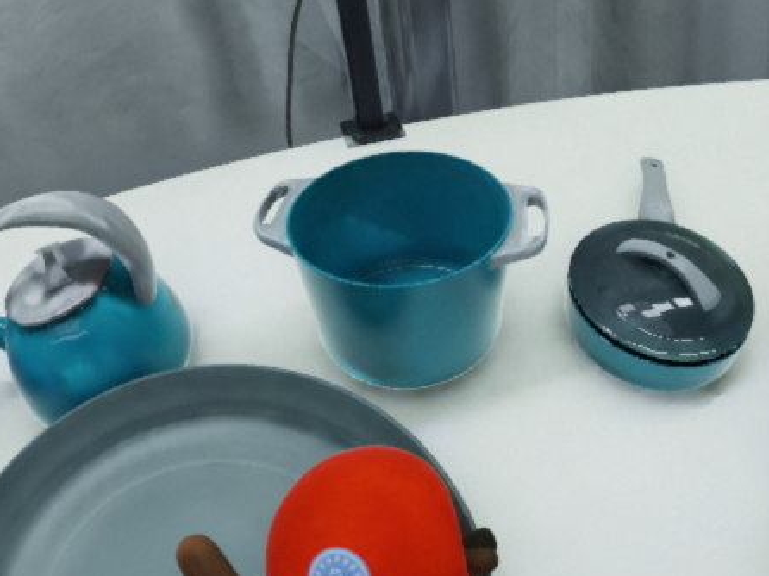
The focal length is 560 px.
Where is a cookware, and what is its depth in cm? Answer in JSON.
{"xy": [681, 302], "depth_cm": 25.3}
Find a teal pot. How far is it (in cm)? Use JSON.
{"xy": [378, 302], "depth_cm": 24.0}
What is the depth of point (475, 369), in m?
0.29
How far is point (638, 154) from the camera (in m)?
0.42
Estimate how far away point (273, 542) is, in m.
0.17
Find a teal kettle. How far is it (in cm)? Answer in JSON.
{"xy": [90, 350], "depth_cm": 27.1}
